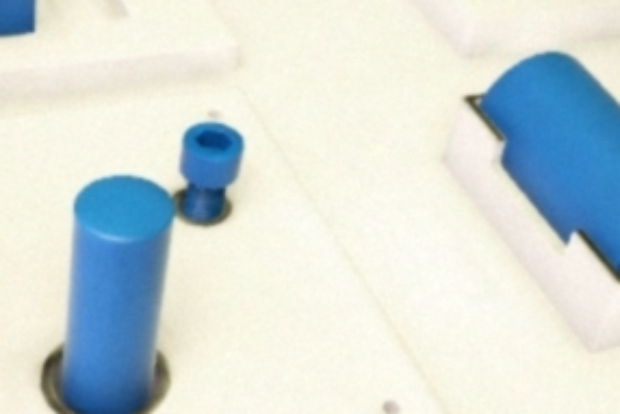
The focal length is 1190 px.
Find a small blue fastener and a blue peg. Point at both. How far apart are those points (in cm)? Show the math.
Small blue fastener: pixel (215, 152), depth: about 23.9 cm
Blue peg: pixel (118, 321), depth: about 19.3 cm
Gap in the image plane: about 2.6 cm
Depth gap = 23.9 - 19.3 = 4.6 cm
Total distance = sqrt(gap in the image plane^2 + depth gap^2) = sqrt(2.6^2 + 4.6^2) = 5.3 cm
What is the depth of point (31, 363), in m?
0.210
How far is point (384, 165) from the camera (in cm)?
29.1
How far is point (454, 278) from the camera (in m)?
0.264
